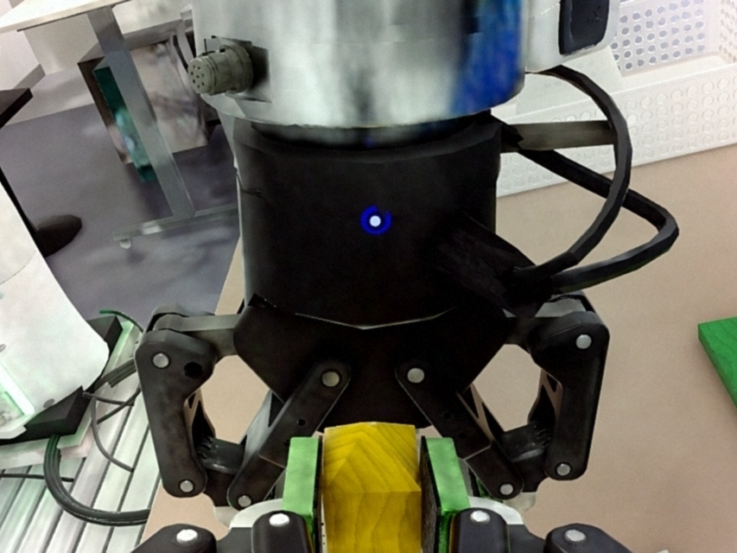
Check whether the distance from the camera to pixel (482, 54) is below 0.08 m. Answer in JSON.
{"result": false}
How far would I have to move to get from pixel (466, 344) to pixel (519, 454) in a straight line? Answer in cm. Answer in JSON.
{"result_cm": 5.0}
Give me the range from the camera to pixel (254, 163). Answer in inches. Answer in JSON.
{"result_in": 8.3}
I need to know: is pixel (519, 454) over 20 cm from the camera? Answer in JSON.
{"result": true}
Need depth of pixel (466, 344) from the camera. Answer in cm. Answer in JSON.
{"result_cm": 24.8}
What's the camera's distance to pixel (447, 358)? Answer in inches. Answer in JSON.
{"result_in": 9.8}
